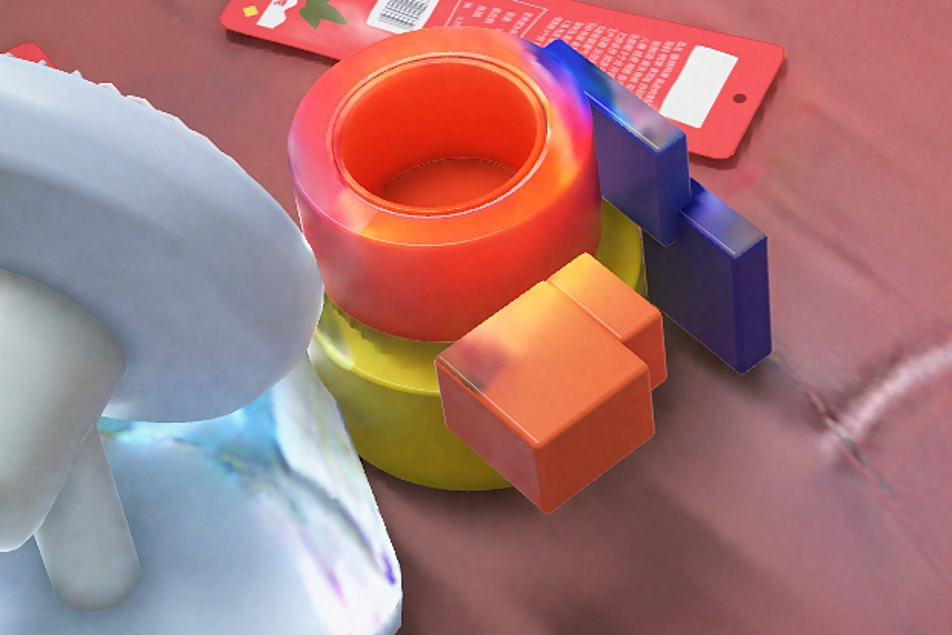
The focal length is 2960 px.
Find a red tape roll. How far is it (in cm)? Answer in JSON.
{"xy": [491, 132], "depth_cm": 110.7}
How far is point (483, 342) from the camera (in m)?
1.001
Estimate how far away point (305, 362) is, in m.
1.108
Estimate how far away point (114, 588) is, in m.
1.028
